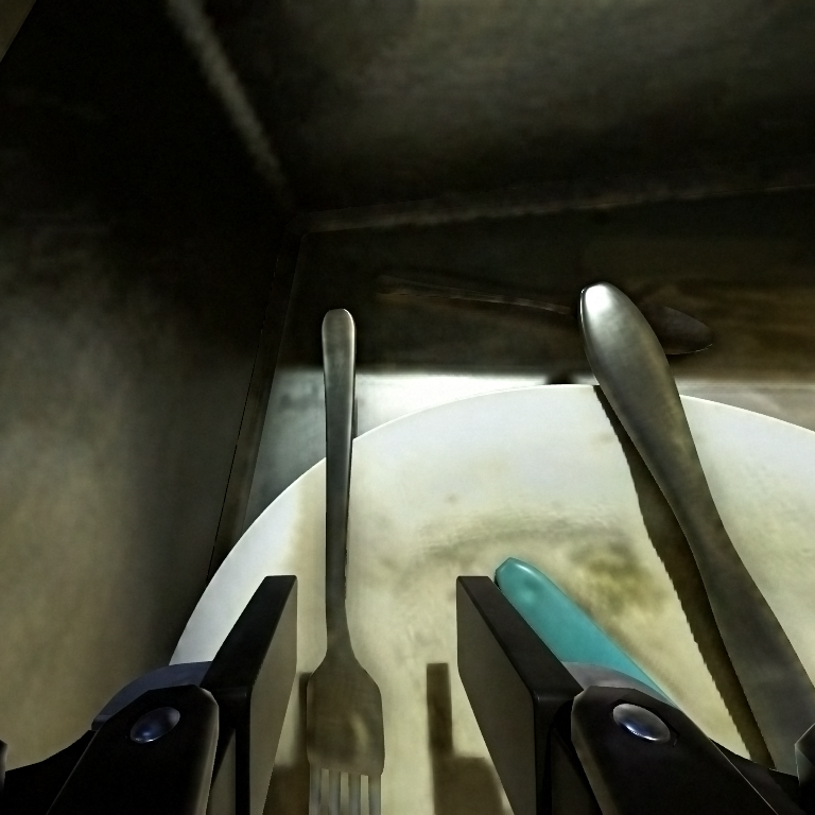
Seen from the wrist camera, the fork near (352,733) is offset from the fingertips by 6 mm to the left.
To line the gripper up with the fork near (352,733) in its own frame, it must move 56 mm down.
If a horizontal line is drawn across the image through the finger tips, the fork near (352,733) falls below it.
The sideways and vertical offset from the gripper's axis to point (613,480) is 79 mm to the right and 25 mm up.
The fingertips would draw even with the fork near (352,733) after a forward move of 38 mm.
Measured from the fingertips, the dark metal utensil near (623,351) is 109 mm away.
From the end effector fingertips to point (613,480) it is 90 mm.
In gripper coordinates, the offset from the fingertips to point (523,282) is 72 mm to the right, 108 mm up and 81 mm forward.
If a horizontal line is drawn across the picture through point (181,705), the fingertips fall above it.
